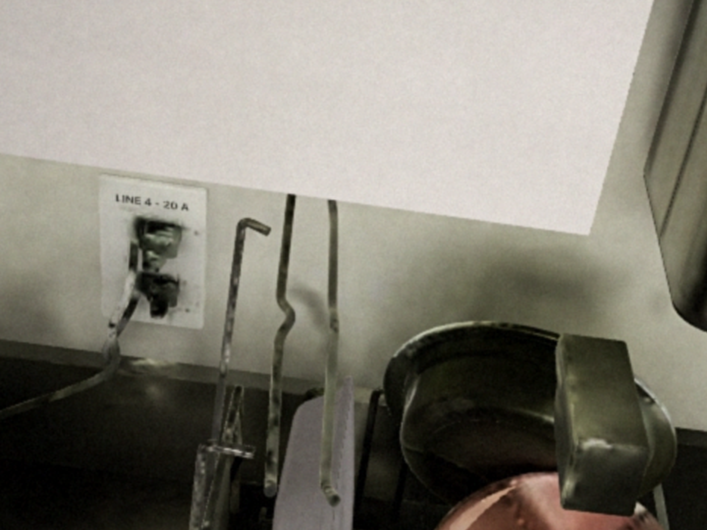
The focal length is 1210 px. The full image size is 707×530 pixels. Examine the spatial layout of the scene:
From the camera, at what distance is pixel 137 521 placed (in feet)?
2.944

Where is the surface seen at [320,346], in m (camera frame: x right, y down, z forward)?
(-0.024, 0.059, 0.876)

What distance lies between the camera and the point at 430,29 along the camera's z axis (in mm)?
391

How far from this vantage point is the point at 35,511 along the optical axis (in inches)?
35.28

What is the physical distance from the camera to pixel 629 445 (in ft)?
1.507

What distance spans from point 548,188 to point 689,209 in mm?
231

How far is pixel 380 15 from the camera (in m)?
0.390

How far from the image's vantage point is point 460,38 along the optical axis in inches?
15.43

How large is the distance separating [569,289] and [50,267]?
360mm

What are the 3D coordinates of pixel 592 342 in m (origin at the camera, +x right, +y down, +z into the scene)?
(0.104, 0.034, 0.520)

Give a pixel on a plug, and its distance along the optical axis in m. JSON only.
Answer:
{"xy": [165, 247], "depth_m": 0.802}

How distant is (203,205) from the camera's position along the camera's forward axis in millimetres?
811

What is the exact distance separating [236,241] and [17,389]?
0.348 m

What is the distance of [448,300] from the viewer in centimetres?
84.5

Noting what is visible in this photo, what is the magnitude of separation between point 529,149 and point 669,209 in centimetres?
27.8
